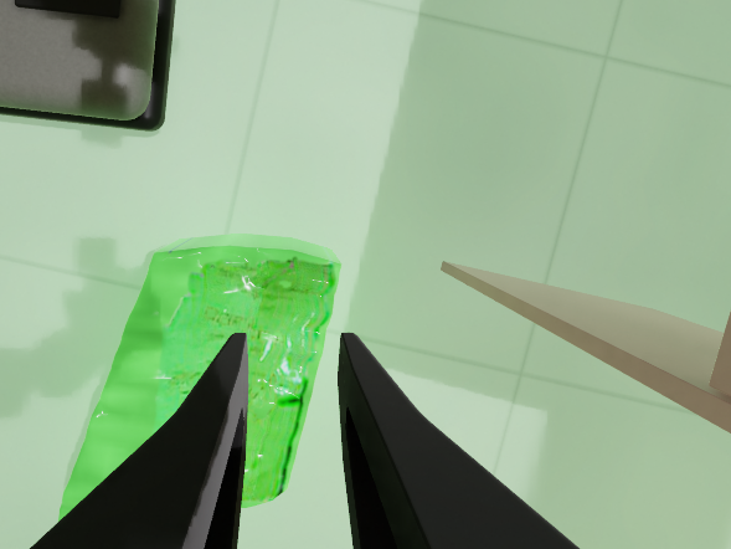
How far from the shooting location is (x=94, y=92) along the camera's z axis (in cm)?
66.3

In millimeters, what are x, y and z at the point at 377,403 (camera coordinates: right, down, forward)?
(1, 19, 81)

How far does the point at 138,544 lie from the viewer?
5.0 cm

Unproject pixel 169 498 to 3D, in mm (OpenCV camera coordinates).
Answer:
(-22, 24, 57)

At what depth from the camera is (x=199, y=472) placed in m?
0.06

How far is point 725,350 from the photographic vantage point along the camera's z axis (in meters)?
0.41

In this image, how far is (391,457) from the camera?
68mm

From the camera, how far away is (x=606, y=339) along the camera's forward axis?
1.747 ft

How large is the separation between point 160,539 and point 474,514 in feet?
0.11

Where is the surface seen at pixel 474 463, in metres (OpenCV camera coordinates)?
(0.012, 0.023, 0.069)

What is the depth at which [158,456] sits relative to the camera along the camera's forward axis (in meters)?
0.06

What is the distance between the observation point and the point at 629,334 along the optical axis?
24.09 inches

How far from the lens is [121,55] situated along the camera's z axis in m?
0.66
